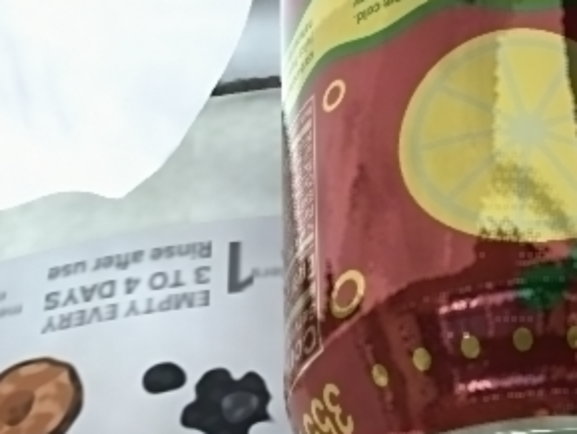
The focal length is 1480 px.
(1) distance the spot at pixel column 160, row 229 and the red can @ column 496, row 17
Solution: roughly 99mm
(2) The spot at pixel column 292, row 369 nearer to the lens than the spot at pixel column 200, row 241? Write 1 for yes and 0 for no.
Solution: 1
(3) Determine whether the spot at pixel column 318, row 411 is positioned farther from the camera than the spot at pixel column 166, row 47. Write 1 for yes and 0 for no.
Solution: 0
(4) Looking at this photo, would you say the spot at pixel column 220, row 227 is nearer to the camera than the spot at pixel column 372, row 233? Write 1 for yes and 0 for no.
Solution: 0
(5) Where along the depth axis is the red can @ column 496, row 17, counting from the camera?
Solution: roughly 199mm
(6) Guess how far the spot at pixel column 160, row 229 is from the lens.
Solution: roughly 278mm
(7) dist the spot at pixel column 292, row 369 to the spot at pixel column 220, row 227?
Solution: roughly 82mm
